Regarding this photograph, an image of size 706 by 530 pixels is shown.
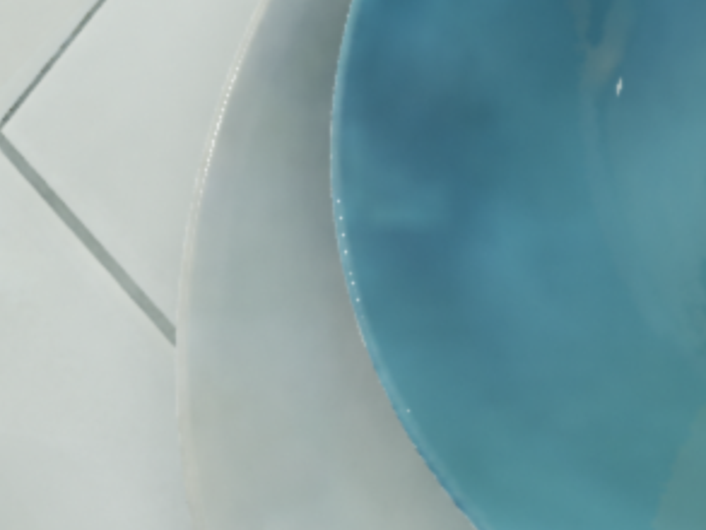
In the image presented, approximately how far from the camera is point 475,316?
15.2cm

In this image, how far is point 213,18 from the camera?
0.241 meters

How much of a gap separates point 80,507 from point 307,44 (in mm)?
93

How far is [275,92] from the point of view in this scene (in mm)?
190

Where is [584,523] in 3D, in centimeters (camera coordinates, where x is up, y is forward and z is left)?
(-2.9, 13.3, -2.6)

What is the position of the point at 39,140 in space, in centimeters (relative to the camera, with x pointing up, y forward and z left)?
(2.6, 25.2, 6.4)

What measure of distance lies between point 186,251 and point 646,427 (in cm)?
7.3

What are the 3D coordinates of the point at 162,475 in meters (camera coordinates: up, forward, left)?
(-0.037, 0.214, 0.033)

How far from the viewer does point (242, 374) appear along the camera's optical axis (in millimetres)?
179

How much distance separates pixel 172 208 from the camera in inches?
9.09

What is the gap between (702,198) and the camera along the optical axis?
0.562 feet

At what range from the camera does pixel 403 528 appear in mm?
174

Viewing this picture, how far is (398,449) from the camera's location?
17.9 cm

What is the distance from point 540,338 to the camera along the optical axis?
156 mm
